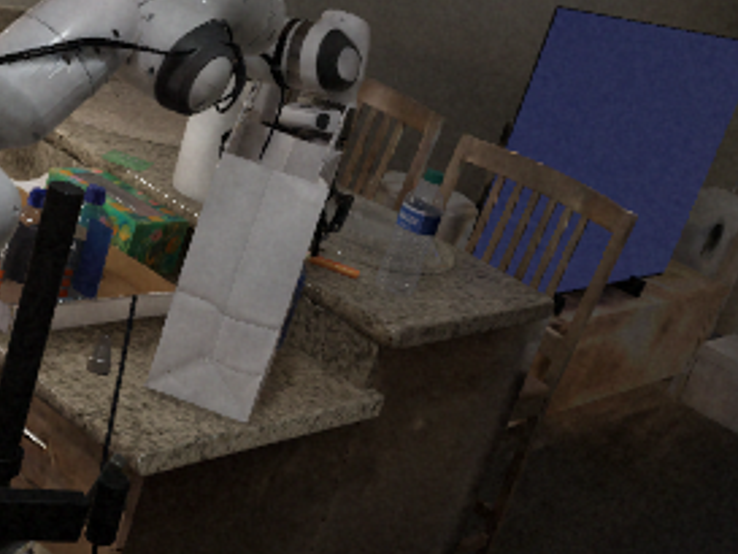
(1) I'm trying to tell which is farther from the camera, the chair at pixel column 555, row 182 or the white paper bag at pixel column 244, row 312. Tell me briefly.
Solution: the chair
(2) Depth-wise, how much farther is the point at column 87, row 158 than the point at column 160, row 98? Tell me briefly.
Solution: Around 2.6ft deeper.
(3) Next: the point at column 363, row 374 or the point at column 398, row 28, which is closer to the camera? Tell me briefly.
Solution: The point at column 363, row 374, I think.
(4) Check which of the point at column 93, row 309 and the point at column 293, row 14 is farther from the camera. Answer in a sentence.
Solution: The farther one is the point at column 293, row 14.
